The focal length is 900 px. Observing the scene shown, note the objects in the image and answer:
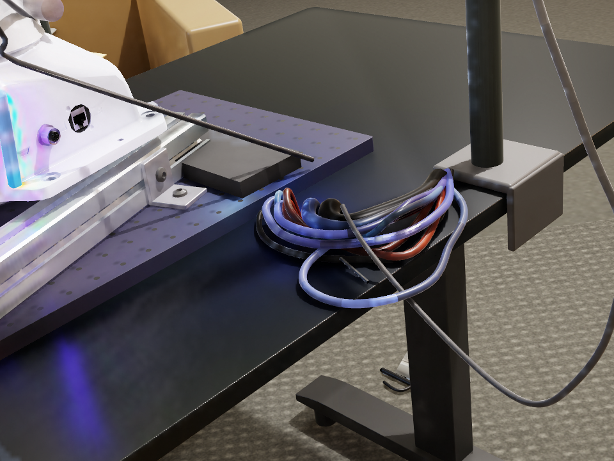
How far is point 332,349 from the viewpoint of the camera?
73.25 inches

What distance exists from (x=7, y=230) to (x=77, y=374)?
145 mm

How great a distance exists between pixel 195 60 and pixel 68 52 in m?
0.487

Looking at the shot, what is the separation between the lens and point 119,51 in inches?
81.03

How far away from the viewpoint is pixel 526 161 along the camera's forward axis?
796mm

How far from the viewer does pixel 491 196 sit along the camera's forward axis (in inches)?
30.29

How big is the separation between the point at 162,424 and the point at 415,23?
2.724 feet

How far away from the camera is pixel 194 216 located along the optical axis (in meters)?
0.770

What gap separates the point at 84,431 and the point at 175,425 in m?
0.058

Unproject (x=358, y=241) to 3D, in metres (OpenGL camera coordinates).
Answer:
(0.039, -0.008, -0.689)

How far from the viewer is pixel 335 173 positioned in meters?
0.846

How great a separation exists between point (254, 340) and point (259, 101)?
476 millimetres

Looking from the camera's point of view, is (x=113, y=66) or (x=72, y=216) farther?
(x=113, y=66)

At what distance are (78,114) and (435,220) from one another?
1.007 ft

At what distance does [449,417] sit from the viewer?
1373 millimetres

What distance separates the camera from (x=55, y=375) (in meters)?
0.613

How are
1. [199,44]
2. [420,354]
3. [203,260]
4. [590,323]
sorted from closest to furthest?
[203,260], [420,354], [199,44], [590,323]

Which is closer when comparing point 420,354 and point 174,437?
point 174,437

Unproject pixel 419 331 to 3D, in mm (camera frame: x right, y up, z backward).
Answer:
(166, -150, -1340)

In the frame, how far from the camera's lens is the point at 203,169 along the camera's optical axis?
815 millimetres

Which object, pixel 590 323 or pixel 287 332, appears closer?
pixel 287 332

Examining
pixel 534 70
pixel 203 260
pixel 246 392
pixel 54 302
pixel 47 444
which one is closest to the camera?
pixel 47 444

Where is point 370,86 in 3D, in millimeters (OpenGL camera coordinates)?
(73, 166, -1042)
